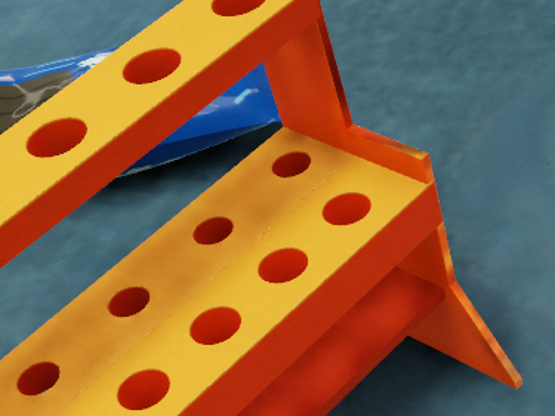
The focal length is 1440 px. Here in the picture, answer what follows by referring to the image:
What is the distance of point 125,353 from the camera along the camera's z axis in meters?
0.289

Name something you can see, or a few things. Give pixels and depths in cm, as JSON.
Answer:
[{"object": "orange-yellow rack", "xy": [191, 367], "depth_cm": 28.1}]

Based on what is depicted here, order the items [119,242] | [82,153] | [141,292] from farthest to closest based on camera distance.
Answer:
1. [119,242]
2. [141,292]
3. [82,153]

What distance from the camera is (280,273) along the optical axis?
306 millimetres

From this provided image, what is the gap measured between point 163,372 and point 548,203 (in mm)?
137

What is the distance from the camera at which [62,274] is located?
15.98 inches

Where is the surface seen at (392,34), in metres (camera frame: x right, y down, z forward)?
(0.037, -0.055, 0.456)

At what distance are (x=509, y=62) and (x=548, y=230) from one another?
7.7 centimetres

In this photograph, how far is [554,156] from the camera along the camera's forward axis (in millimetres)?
392

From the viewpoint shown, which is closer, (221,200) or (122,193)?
(221,200)

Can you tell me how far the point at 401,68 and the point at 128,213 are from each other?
9.5 centimetres

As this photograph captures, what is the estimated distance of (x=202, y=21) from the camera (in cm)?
29.2

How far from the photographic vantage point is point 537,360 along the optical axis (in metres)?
0.337

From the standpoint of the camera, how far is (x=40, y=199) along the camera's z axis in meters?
0.262

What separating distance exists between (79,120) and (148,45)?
0.024 metres

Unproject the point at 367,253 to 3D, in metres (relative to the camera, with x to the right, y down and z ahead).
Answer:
(0.019, 0.009, 0.298)

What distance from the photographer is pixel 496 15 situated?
45.0 cm

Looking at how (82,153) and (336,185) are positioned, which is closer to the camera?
(82,153)
